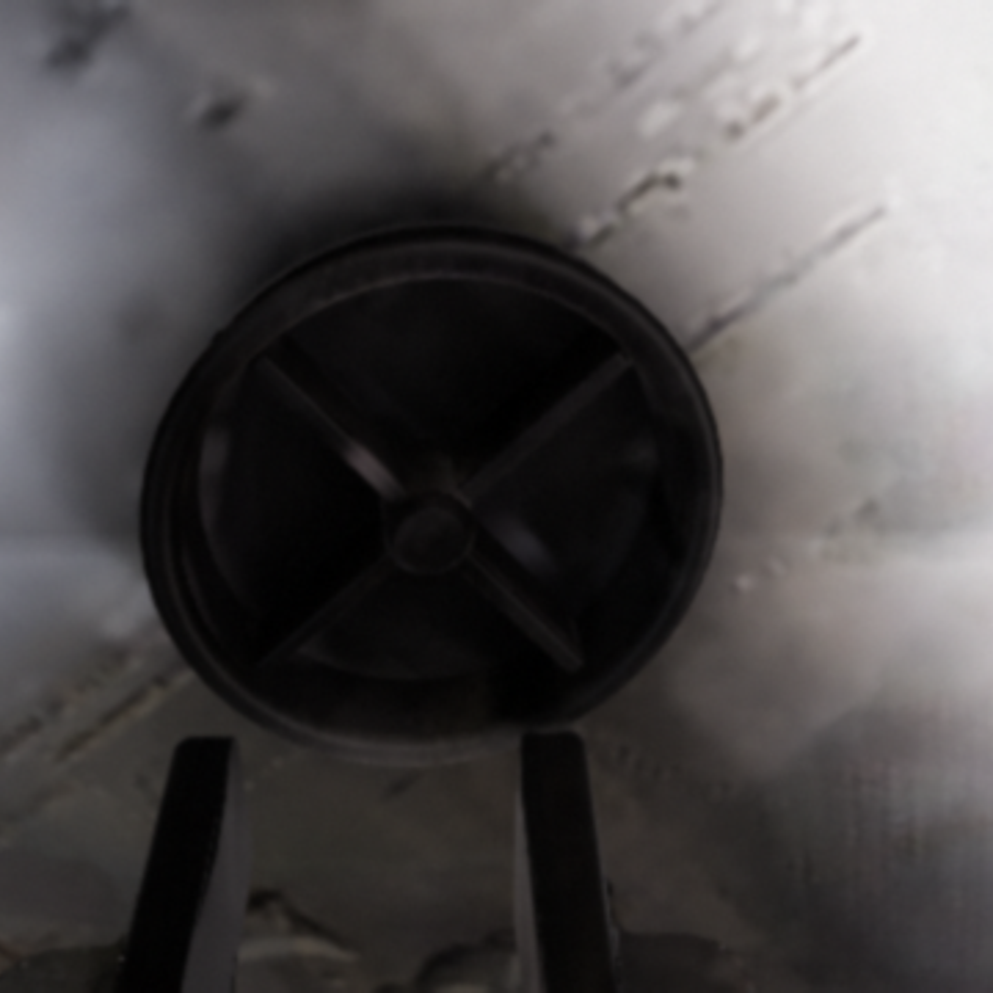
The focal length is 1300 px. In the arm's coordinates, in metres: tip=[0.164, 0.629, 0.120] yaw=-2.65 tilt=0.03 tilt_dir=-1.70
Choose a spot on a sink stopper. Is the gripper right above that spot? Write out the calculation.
Sink stopper: pixel (503, 572)
Spot straight below the gripper: (393, 558)
Gap right in the image ≈ 0.017 m
Gap up in the image ≈ -0.007 m
Image right, in the arm's axes = (cos(yaw), sin(yaw)) = (cos(-2.65), sin(-2.65)) = (-0.882, -0.472)
Image up, in the arm's axes = (-sin(yaw), cos(yaw)) = (0.472, -0.882)
Move = gap right × image right + gap up × image up = 0.017 × (-0.882, -0.472) + (-0.007) × (0.472, -0.882) = (-0.018, -0.002) m
Target = tip + move = (0.164, 0.629) + (-0.018, -0.002) = (0.146, 0.627) m
Distance to move = √((-0.018)² + (-0.002)²) = 0.018 m
Lined up (within 0.02 m)? 0.018 < 0.02, so yes
